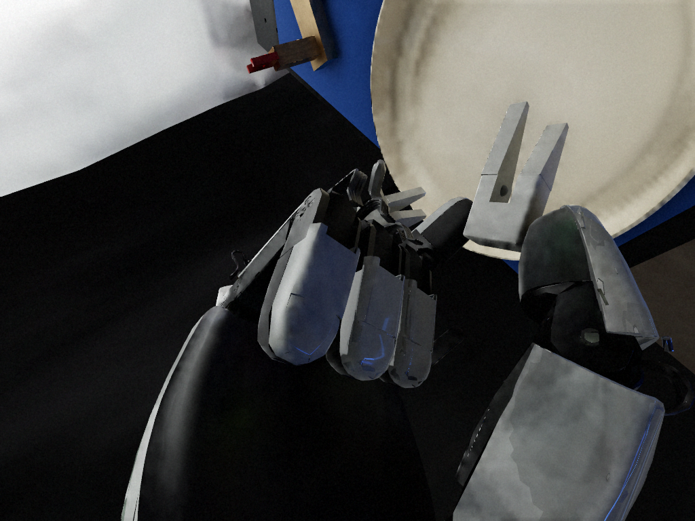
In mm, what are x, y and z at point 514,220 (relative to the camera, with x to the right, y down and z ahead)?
(63, -15, 101)

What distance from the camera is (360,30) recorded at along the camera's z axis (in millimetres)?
233

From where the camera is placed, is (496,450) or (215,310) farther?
(215,310)

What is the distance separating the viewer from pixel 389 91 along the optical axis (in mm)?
224

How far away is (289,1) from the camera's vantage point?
29.0cm

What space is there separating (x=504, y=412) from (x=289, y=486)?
0.053 m

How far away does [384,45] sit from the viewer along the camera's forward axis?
0.647ft

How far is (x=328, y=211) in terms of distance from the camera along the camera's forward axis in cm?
7.8

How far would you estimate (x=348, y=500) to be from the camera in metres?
0.068

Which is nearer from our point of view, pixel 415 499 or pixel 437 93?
pixel 415 499

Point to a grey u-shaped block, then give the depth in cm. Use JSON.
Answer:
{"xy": [529, 196], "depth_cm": 9.9}

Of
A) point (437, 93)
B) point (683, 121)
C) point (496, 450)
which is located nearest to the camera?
point (496, 450)

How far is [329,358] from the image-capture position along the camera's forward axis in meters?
0.072

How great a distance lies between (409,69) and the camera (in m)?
0.208

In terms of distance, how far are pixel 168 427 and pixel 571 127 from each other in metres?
0.214

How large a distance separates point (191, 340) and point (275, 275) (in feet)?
0.140

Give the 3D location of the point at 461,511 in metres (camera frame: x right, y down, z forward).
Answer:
(0.026, 0.056, 0.060)

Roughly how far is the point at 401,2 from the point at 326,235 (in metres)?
0.198
